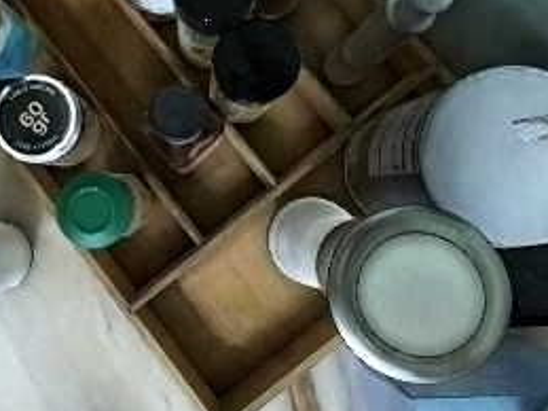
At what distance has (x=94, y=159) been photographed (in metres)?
0.379

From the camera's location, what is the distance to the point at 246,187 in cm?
39.7

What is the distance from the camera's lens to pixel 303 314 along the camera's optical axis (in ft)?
1.334

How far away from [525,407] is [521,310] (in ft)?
0.380

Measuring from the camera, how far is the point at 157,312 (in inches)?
15.38

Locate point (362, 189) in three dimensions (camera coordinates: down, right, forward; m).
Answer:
(-0.014, 0.050, 0.376)

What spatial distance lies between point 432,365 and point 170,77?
10.31 inches

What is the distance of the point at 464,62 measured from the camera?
0.377 metres

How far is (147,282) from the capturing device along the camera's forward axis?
1.275 feet

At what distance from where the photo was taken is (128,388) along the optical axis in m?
0.398

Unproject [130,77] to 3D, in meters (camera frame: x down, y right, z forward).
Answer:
(-0.098, -0.114, 0.380)

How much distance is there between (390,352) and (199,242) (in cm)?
16.8

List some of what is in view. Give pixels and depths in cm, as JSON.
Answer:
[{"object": "salt grinder", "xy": [284, 248], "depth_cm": 35.8}]

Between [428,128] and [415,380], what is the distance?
112 mm

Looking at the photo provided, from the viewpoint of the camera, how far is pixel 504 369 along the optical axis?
1.100 feet
